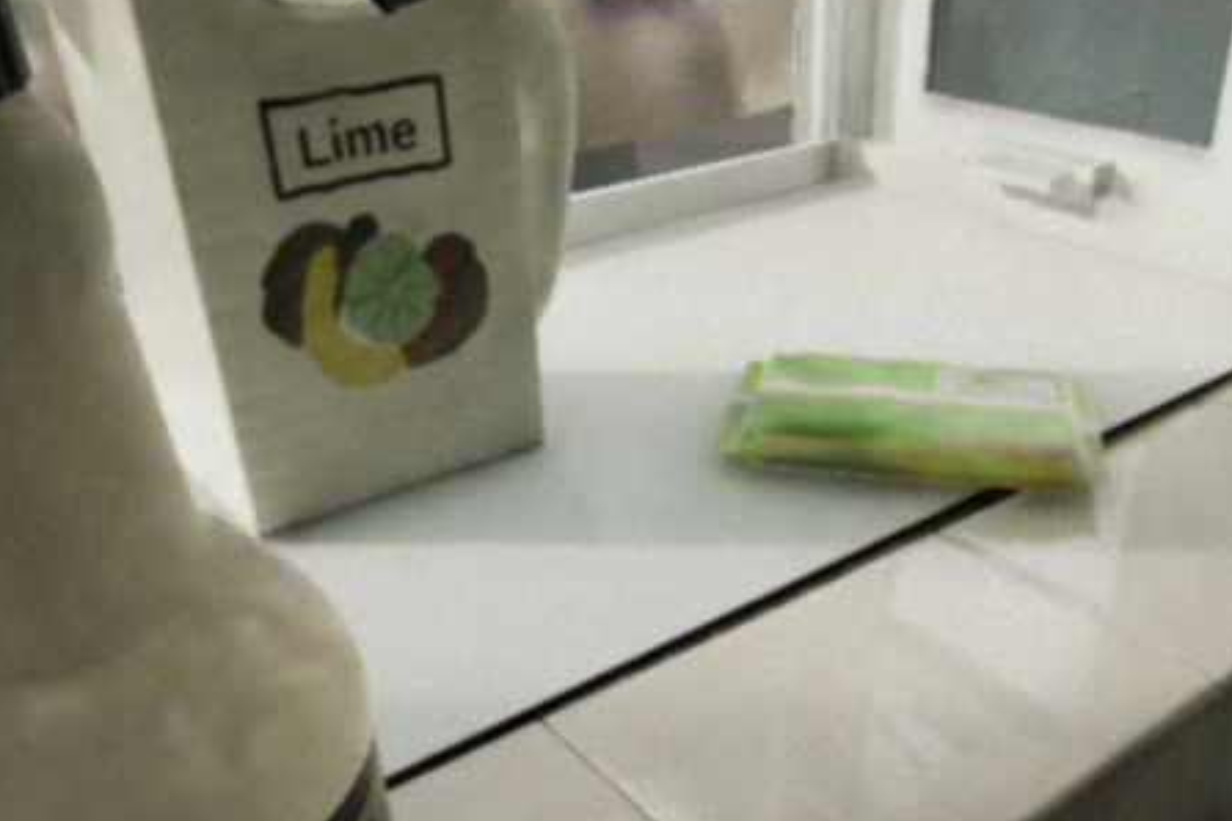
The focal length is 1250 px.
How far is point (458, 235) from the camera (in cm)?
40.0
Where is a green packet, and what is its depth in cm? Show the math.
Position in the image: (850, 406)
Opposite edges: (730, 404), (1099, 435)
Size in pixels = sqrt((1099 - 730)**2 + (435 - 404)**2) = 370 px
Real size ~ 13.3 cm
Distance from the camera = focal length * real size / size in pixels = 1250 * 13.3 / 370 = 44.9 cm
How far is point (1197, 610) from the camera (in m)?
0.375
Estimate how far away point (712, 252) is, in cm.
64.4
